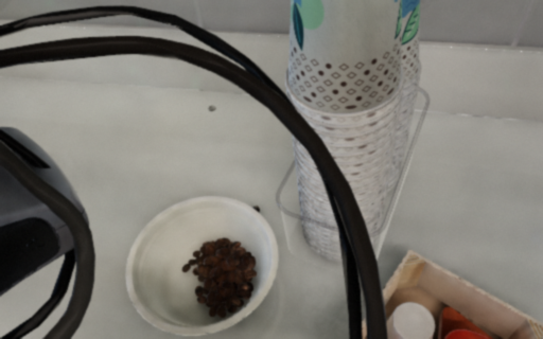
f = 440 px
<question>Taking pixel (16, 225) as the closer one, how much farther is pixel (307, 199)?</question>
<answer>28.3 centimetres.</answer>
<question>State how much farther from the camera pixel (246, 118) is than pixel (370, 270).</question>
<answer>53.7 centimetres.</answer>
<question>From where this photo was taken, how far away is pixel (292, 324)?</question>
<answer>44.4 centimetres.</answer>
<question>quick q: pixel (349, 190) farther from cam than pixel (110, 203)?</question>
<answer>No.</answer>
<question>Any idea how far pixel (307, 199) is from pixel (370, 270)?</question>
<answer>31.0 centimetres.</answer>
